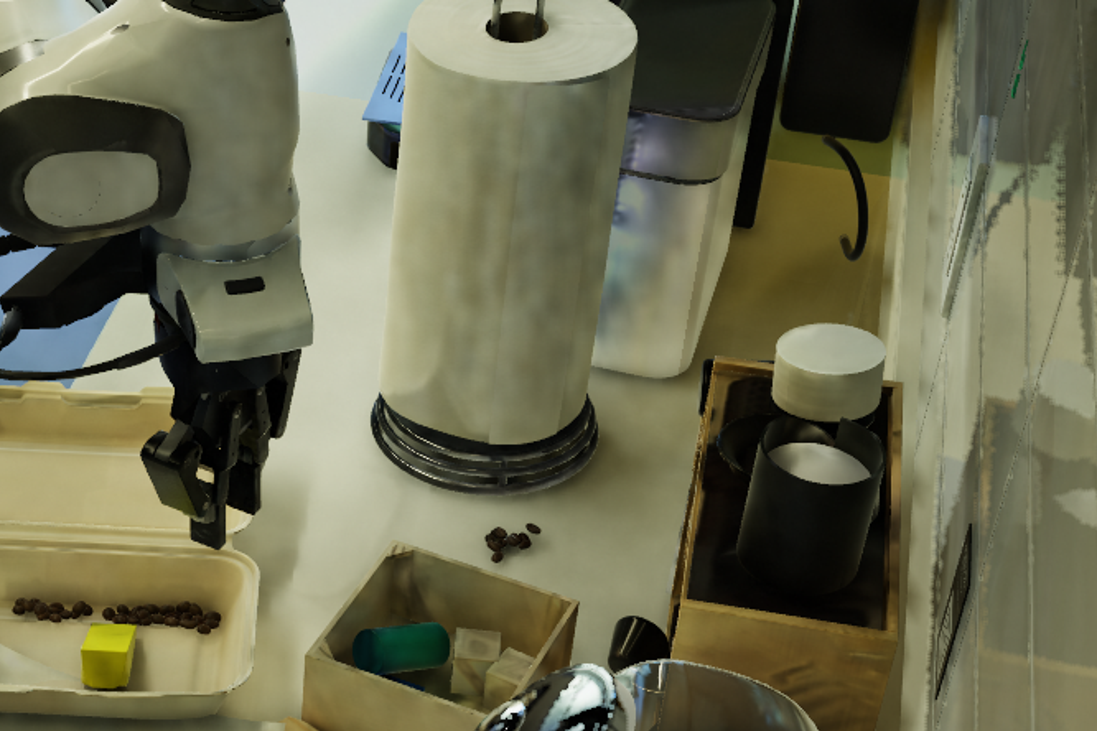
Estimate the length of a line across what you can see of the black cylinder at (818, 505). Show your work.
Real size: about 6.6 cm
Edges: (749, 488), (871, 519)
Apparent size = sqrt((871 - 749)^2 + (519 - 488)^2) = 126 px
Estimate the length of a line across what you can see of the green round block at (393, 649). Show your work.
Real size: about 6.4 cm
Edges: (352, 654), (449, 643)
Apparent size = sqrt((449 - 352)^2 + (654 - 643)^2) = 98 px
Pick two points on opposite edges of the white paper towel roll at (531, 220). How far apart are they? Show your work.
Real size: about 14.6 cm
Edges: (393, 209), (610, 227)
Apparent size = sqrt((610 - 393)^2 + (227 - 209)^2) = 218 px
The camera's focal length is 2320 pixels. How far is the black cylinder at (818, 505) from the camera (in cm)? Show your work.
Distance = focal length * real size / apparent size = 2320 * 6.6 / 126 = 121.5 cm
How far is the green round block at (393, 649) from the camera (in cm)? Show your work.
Distance = focal length * real size / apparent size = 2320 * 6.4 / 98 = 151.5 cm
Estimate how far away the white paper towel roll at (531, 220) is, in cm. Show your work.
Distance = focal length * real size / apparent size = 2320 * 14.6 / 218 = 155.4 cm
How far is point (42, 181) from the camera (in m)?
1.159
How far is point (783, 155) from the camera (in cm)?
205.0
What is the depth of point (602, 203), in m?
1.535
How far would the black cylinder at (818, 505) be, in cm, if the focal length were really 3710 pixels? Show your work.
Distance = focal length * real size / apparent size = 3710 * 6.6 / 126 = 194.3 cm
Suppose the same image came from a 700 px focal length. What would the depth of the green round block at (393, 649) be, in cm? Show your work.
Distance = focal length * real size / apparent size = 700 * 6.4 / 98 = 45.7 cm
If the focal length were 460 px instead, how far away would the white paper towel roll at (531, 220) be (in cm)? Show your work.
Distance = focal length * real size / apparent size = 460 * 14.6 / 218 = 30.8 cm
